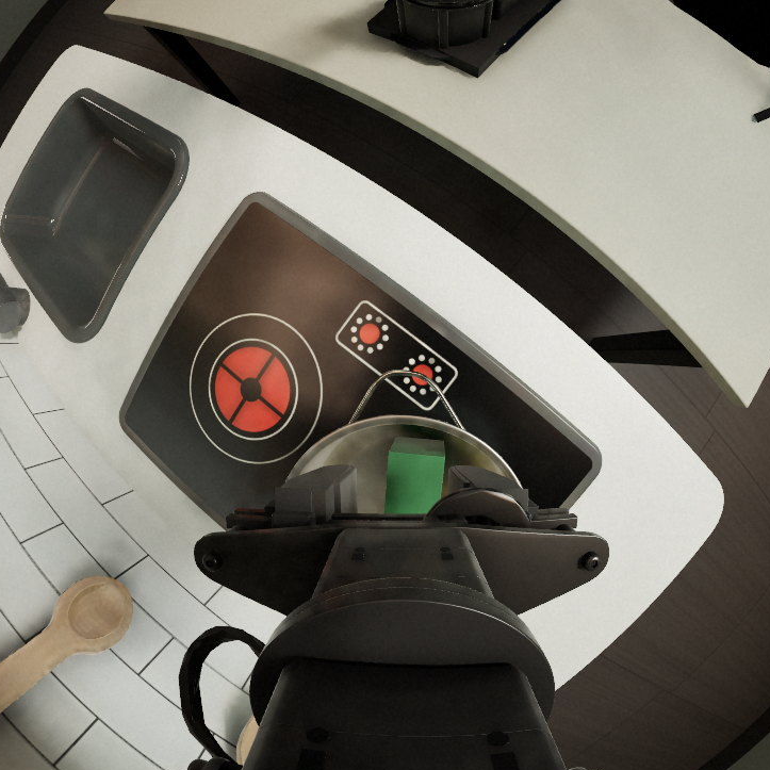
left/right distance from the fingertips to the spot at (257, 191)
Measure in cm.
9.1 centimeters to the left
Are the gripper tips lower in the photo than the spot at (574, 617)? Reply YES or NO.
NO
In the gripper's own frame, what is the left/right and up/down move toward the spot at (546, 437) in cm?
8.2 centimeters to the right, 1.2 centimeters up
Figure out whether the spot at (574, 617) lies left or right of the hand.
Right
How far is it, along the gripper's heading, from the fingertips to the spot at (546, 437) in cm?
6.6 centimeters
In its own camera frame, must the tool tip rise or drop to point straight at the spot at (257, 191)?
Up
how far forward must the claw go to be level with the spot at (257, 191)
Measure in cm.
7.5 centimeters
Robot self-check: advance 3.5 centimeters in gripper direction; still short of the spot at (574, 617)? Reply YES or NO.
YES
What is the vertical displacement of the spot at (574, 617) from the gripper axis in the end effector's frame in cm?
11.6 centimeters down
